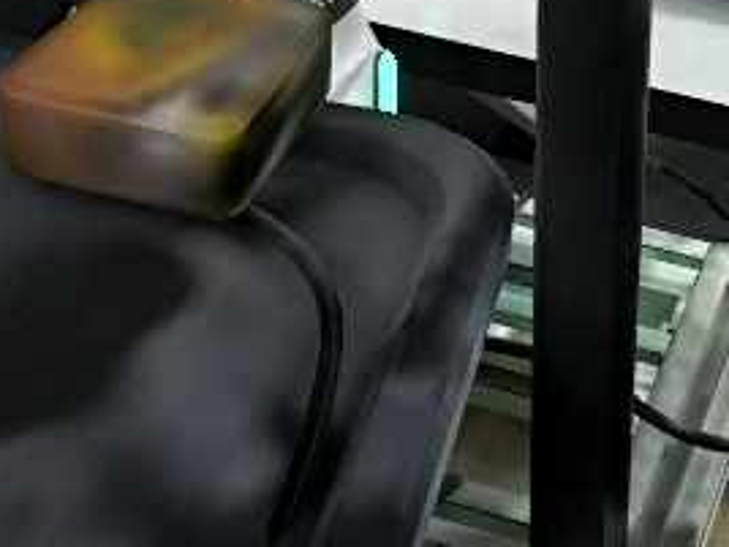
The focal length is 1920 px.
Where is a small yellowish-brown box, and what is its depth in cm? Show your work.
Location: (178, 39)
Edges: (27, 51), (309, 122)
Span in the image = sqrt((309 - 27)^2 + (122 - 51)^2) = 291 px
Actual span ≈ 9.0 cm
Depth = focal length * actual span / span in the image = 1920 * 9.0 / 291 = 59.4 cm
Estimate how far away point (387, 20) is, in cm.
103.7
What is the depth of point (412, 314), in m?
0.540
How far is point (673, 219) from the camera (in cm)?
103.8
